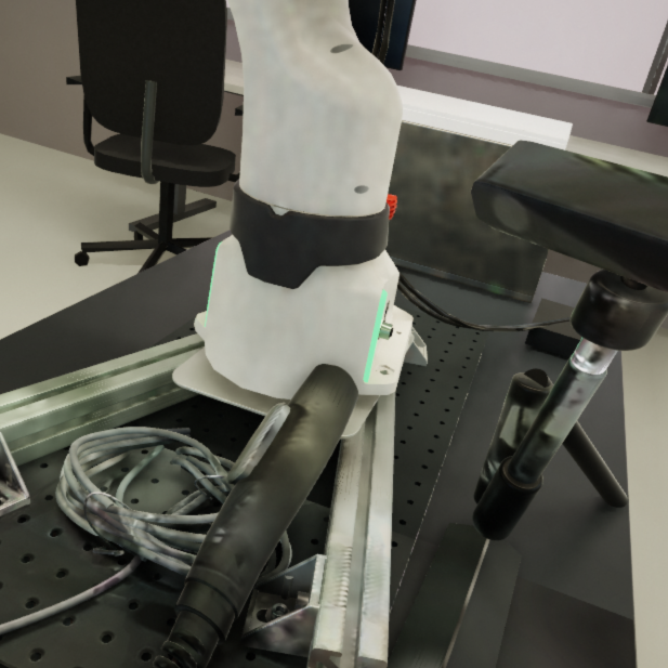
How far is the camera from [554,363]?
2.646 ft

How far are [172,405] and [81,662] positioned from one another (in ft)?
0.833

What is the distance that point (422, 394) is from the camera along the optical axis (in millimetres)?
661

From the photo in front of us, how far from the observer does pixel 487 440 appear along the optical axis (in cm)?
62.9

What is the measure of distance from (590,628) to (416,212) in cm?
64.4

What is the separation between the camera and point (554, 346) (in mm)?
820

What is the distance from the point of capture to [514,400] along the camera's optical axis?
1.367 feet

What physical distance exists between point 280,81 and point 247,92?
0.038 meters

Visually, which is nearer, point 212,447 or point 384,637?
point 384,637

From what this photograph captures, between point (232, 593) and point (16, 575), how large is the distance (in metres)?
0.136

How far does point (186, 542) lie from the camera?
1.338 feet

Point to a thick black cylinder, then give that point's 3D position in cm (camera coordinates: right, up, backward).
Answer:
[292, 430], at (-2.7, -6.4, -43.9)

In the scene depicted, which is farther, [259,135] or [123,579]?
[259,135]

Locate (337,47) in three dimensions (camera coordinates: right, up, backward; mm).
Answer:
(2, 184, -436)

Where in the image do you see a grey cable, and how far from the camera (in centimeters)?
(69, 484), 41.4 centimeters

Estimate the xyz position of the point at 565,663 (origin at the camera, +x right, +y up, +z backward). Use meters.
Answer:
(0.146, -0.208, -0.411)

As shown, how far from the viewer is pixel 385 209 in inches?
19.44

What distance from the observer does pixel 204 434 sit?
21.42 inches
